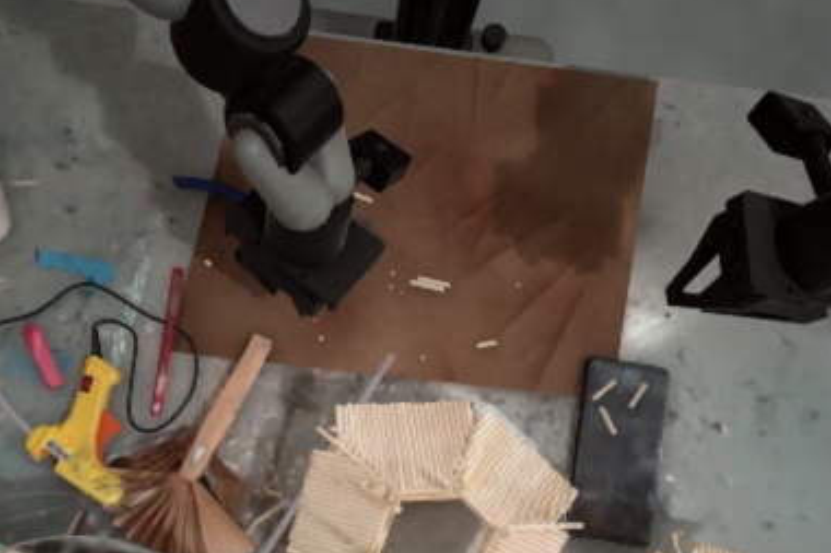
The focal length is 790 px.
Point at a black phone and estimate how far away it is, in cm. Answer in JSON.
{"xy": [624, 479], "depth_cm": 72.2}
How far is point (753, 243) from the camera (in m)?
0.483
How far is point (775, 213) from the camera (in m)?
0.496
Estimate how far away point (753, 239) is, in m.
0.483
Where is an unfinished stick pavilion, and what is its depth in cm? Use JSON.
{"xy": [410, 449], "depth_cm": 62.2}
